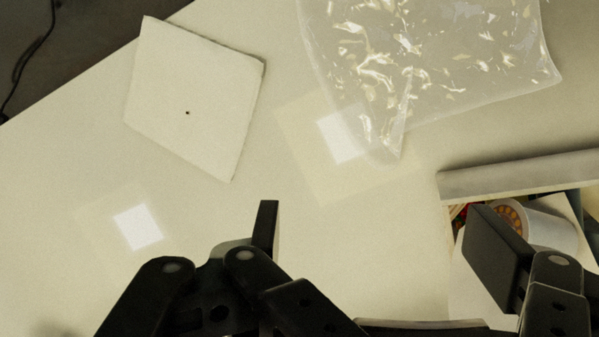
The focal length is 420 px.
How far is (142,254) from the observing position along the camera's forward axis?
454 mm

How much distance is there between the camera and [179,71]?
0.379 meters

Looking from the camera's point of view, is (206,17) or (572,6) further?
(206,17)

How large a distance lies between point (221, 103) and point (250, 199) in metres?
0.094

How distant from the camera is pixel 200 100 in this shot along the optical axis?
38.3 cm

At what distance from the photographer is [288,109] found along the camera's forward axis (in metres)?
0.367

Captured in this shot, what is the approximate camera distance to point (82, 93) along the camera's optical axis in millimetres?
412

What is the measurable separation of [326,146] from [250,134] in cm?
7.1

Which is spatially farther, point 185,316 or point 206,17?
point 206,17

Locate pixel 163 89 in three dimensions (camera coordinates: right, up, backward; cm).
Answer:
(-12.5, 7.3, -38.8)

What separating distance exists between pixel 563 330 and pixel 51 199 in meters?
0.498

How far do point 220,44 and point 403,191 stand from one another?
8.00 inches

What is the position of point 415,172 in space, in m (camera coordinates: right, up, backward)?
(0.098, -0.003, -0.357)

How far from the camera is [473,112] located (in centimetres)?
33.2

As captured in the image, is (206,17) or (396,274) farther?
(396,274)

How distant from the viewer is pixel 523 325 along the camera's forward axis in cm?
8.5

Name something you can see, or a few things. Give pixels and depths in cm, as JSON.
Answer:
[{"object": "box", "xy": [537, 169], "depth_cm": 30.5}]

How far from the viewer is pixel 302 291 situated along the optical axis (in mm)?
93
